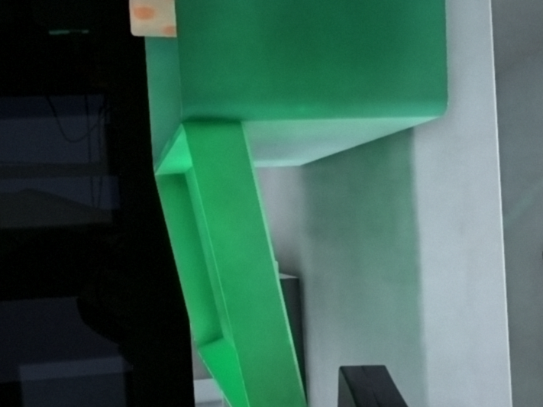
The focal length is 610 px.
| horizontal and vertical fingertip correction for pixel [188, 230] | left: 0.060 meters and up: 0.025 meters |
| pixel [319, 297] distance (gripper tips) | 0.112 meters |
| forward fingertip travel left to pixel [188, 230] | 0.121 meters |
